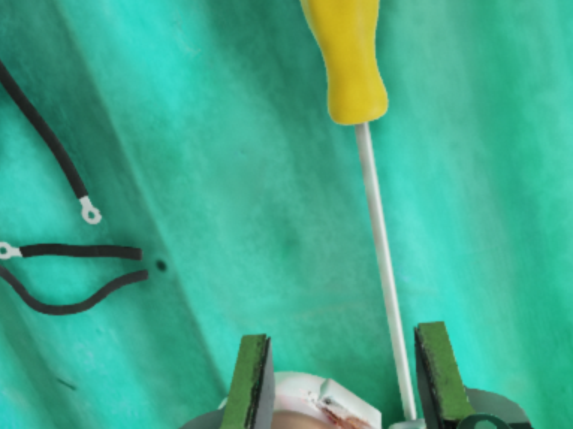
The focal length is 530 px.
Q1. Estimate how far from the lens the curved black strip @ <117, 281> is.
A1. 27 centimeters

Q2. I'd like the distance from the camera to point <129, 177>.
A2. 26 centimeters

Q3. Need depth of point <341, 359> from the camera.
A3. 26 centimeters

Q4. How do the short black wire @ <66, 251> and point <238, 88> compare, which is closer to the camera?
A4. Point <238, 88>

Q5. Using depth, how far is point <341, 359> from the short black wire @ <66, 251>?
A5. 14 centimeters

